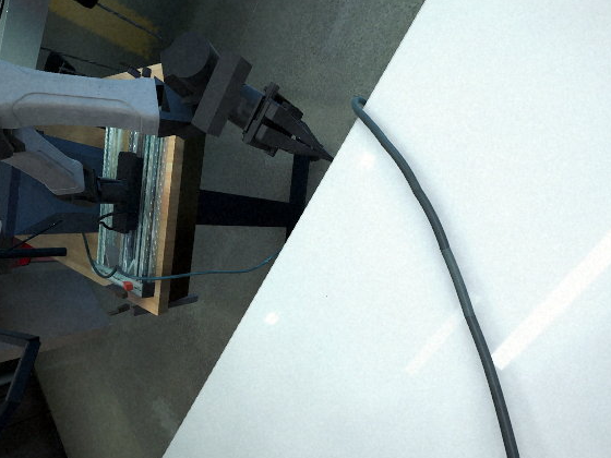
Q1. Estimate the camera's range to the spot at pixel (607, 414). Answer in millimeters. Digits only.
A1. 229

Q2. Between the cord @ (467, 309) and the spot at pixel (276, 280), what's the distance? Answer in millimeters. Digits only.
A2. 218

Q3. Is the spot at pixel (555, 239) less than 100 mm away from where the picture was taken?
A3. No.

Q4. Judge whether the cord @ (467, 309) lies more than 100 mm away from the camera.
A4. Yes.

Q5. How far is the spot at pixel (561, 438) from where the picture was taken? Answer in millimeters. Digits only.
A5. 242

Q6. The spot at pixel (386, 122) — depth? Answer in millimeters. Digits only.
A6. 316

